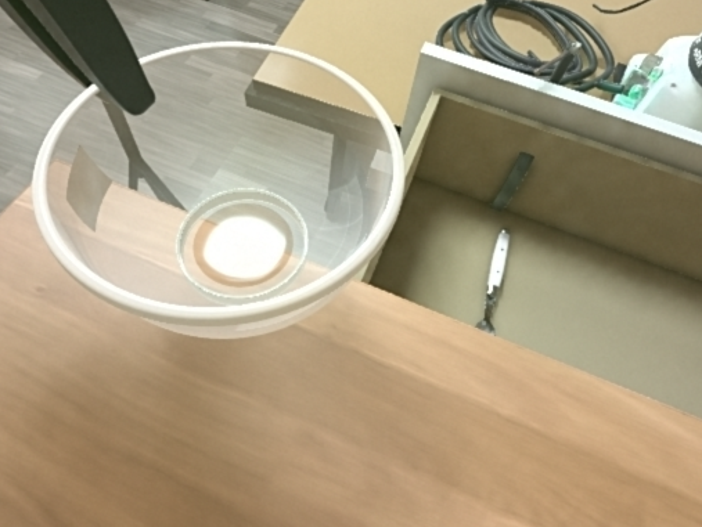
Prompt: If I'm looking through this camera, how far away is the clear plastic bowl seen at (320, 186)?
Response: ~28.2cm

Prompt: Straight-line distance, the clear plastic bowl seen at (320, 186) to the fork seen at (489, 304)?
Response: ~33.3cm

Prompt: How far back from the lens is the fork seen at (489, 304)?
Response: ~54.9cm

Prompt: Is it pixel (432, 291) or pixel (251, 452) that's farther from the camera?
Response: pixel (432, 291)

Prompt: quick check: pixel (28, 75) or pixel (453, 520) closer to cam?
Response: pixel (453, 520)

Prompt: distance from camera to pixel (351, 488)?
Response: ~26.5cm

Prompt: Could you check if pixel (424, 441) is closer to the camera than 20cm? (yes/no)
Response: no

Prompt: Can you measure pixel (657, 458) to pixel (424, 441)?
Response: ~13.7cm

